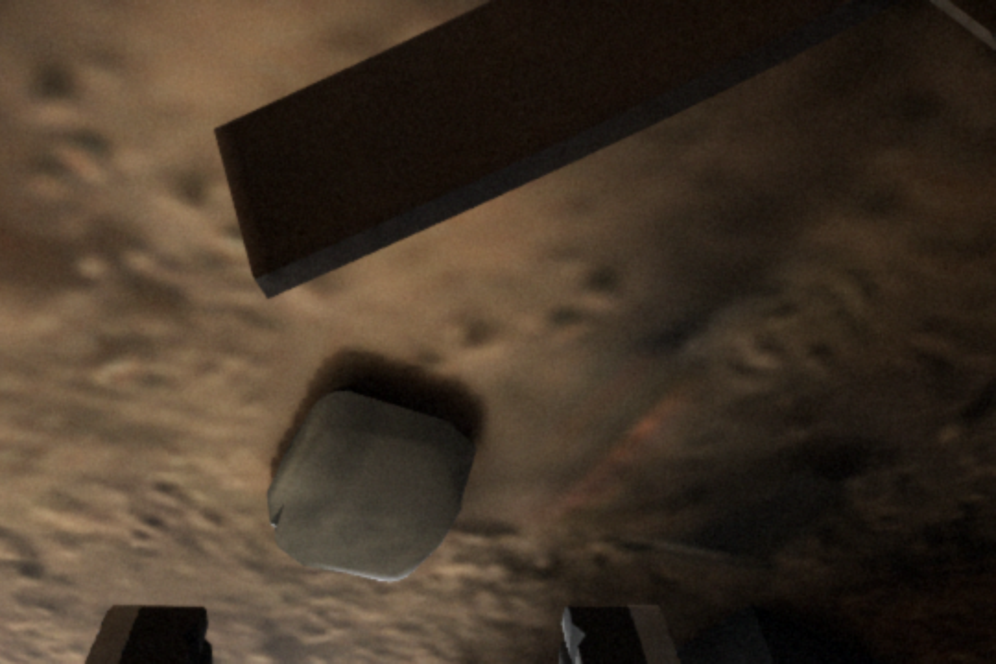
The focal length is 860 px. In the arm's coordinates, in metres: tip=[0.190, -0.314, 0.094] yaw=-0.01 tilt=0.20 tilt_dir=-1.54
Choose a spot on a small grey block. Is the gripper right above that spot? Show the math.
Small grey block: at (369, 458)
Where the gripper would land: (387, 483)
Offset right in the image: about -0.003 m
Offset up in the image: about 0.007 m
Image right, in the arm's axes = (cos(yaw), sin(yaw)) = (cos(-0.01), sin(-0.01)) = (1.000, -0.010)
Image up, in the arm's axes = (-sin(yaw), cos(yaw)) = (0.010, 1.000)
Move = offset right * image right + offset up * image up = -0.003 * (1.000, -0.010) + 0.007 * (0.010, 1.000) = (-0.003, 0.007) m
Target = tip + move = (0.190, -0.314) + (-0.003, 0.007) = (0.187, -0.307) m
Distance to move = sqrt((-0.003)^2 + 0.007^2) = 0.008 m
Lined up (within 0.02 m)? 0.008 < 0.02, so yes
